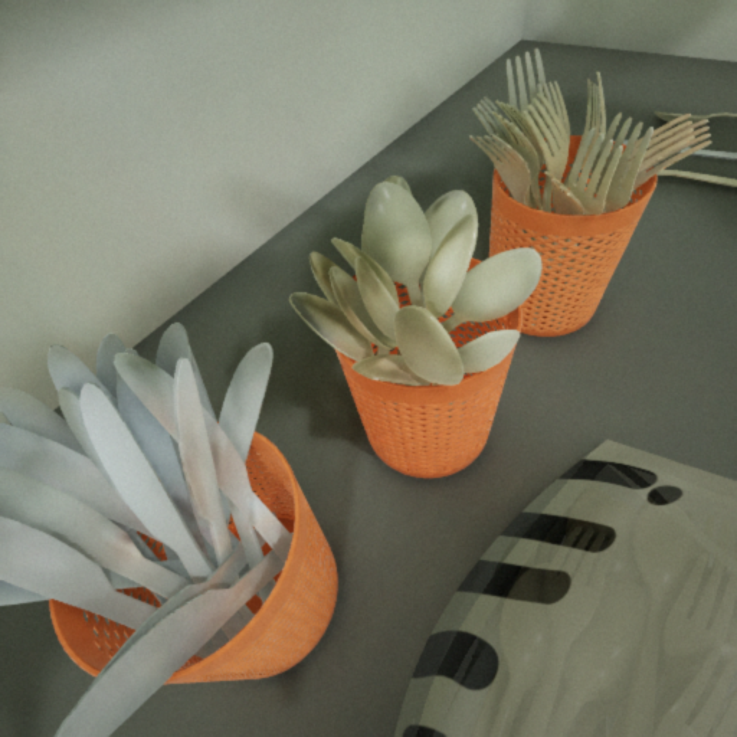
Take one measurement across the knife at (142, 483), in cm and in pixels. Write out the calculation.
True span ≈ 1.7 cm
Edges: (122, 496), (157, 475)
Span in pixels = √((157 - 122)² + (496 - 475)²) = 41 px
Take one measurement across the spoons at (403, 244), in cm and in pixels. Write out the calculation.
True span ≈ 3.3 cm
Edges: (367, 244), (431, 244)
Span in pixels = 431 - 367 = 64 px
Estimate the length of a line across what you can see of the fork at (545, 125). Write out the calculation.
True span ≈ 4.4 cm
Edges: (533, 98), (564, 168)
Span in pixels = √((564 - 533)² + (168 - 98)²) = 77 px
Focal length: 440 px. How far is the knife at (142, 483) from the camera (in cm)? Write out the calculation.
Distance = focal length · true span / span in pixels = 440 · 1.7 / 41 = 18.2 cm
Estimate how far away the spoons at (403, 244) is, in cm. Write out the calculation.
Distance = focal length · true span / span in pixels = 440 · 3.3 / 64 = 22.7 cm
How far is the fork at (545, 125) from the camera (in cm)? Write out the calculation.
Distance = focal length · true span / span in pixels = 440 · 4.4 / 77 = 25.1 cm
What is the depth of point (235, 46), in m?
0.337
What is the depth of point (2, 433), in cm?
14.8
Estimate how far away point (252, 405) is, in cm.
17.3
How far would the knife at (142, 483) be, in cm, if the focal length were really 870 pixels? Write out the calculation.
Distance = focal length · true span / span in pixels = 870 · 1.7 / 41 = 36.1 cm
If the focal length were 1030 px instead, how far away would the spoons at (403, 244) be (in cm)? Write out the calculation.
Distance = focal length · true span / span in pixels = 1030 · 3.3 / 64 = 53.1 cm
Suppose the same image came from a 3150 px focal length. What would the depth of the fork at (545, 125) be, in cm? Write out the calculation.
Distance = focal length · true span / span in pixels = 3150 · 4.4 / 77 = 180.0 cm
